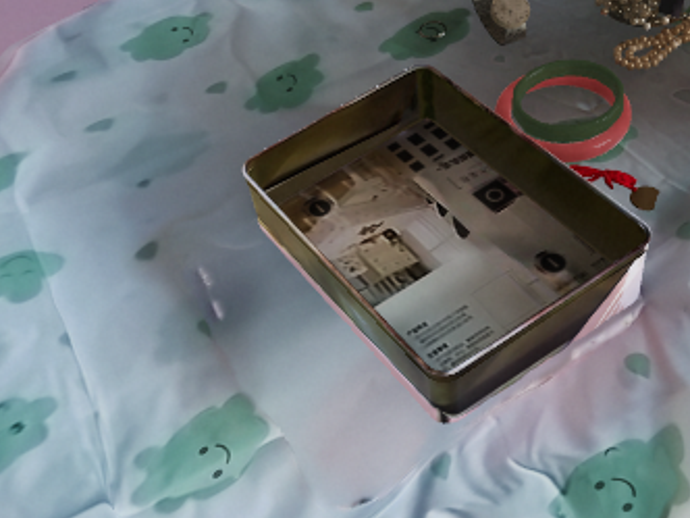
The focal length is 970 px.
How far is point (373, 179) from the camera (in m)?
0.64
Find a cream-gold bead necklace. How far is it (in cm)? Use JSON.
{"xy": [686, 26], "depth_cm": 66.6}
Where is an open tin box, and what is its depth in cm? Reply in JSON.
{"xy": [427, 96], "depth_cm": 65.2}
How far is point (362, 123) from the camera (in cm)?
64.0
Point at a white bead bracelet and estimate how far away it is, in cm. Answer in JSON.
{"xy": [620, 1], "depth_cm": 66.5}
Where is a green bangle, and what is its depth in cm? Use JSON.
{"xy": [547, 71], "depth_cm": 64.5}
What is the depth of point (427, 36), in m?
0.72
